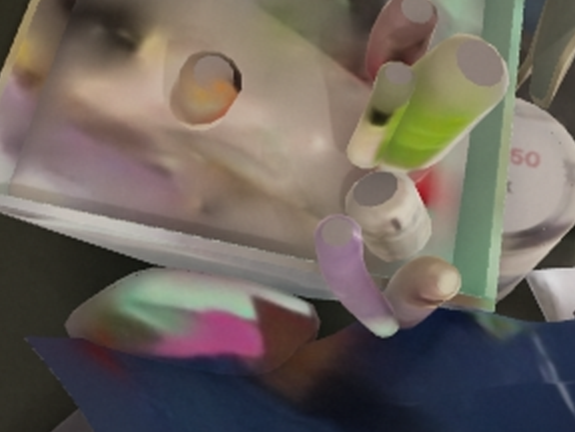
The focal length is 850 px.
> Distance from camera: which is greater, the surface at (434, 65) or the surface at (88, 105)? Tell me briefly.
the surface at (88, 105)
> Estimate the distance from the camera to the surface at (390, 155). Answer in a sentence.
The camera is 12.7in from the surface at (390, 155).
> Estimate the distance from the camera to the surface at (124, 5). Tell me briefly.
Somewhere near 14.6in.
